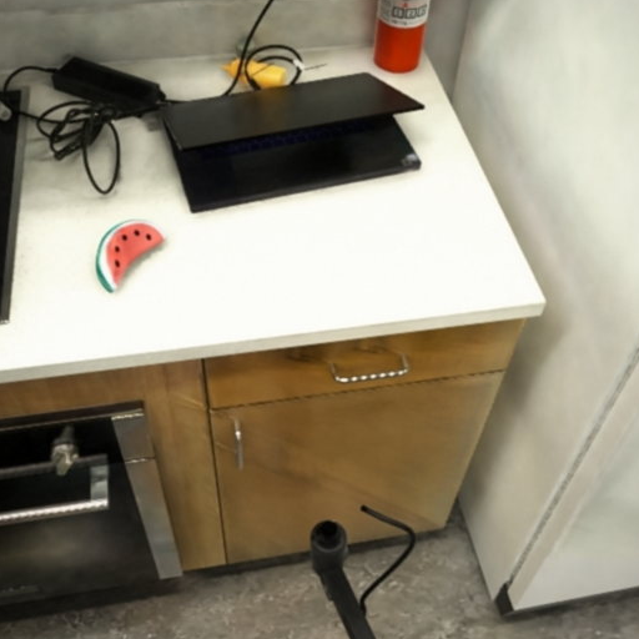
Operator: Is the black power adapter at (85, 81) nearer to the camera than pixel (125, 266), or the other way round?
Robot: Pixel (125, 266)
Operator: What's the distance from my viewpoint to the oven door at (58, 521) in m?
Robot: 1.28 m
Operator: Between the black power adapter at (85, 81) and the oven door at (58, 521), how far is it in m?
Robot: 0.70 m
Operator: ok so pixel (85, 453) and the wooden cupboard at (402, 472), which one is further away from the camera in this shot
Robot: The wooden cupboard at (402, 472)
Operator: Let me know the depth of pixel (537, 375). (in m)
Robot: 1.29 m
